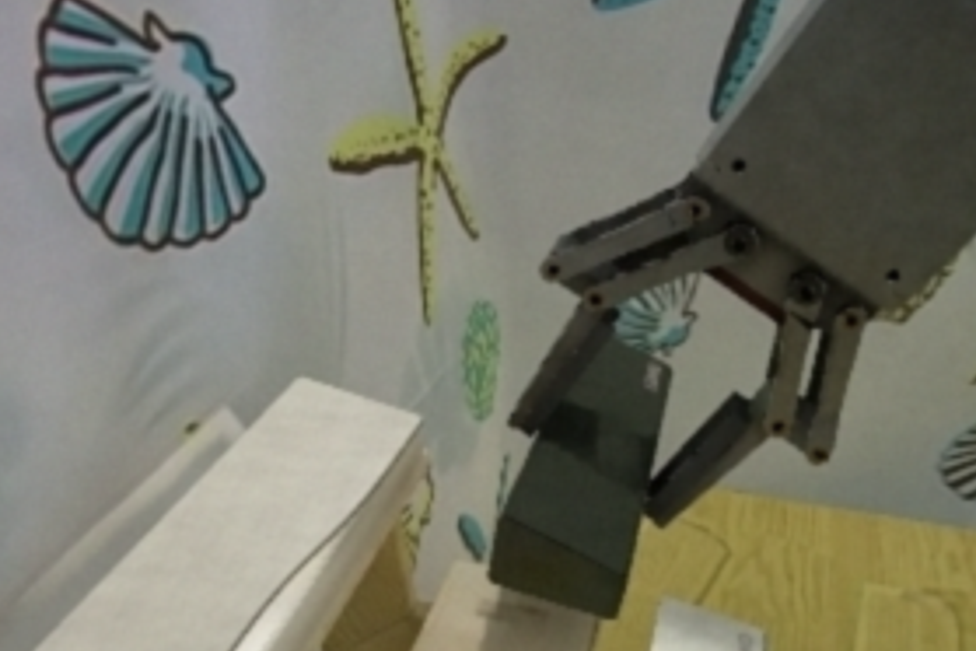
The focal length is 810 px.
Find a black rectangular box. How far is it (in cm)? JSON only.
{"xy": [557, 491], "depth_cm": 30.1}
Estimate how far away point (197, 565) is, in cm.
23.0
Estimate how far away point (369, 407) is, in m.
0.302
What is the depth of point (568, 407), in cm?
34.7
